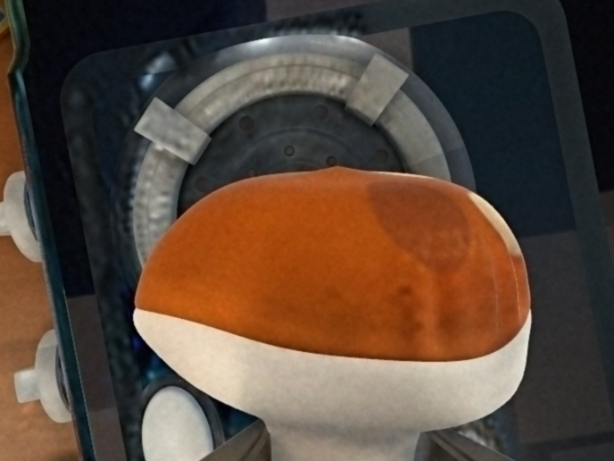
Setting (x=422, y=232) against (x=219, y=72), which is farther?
(x=219, y=72)

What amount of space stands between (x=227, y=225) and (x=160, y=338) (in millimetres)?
19

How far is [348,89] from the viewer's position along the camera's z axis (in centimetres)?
14.0

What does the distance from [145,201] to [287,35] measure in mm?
55

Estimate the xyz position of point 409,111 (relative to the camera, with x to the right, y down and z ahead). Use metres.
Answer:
(0.025, -0.029, 0.141)

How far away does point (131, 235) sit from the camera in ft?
0.480

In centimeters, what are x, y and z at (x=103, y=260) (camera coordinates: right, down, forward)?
(-5.2, 0.8, 14.6)

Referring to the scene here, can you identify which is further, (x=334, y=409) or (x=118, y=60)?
(x=118, y=60)

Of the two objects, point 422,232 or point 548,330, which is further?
point 548,330

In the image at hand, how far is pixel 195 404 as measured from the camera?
14.6 centimetres

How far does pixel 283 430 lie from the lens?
0.079 meters

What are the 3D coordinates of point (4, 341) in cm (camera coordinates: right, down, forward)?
(-10.5, 3.8, 20.1)

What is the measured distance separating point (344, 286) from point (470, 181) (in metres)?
0.095

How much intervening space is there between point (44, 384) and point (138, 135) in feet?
0.238

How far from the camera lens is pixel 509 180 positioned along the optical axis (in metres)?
0.148

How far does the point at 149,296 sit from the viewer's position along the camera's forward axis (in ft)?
0.251

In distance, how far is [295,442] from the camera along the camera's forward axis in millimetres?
79

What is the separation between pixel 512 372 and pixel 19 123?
0.132 metres

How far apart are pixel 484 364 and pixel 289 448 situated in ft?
0.099

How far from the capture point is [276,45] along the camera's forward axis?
14.7cm

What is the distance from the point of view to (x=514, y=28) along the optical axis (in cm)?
14.8
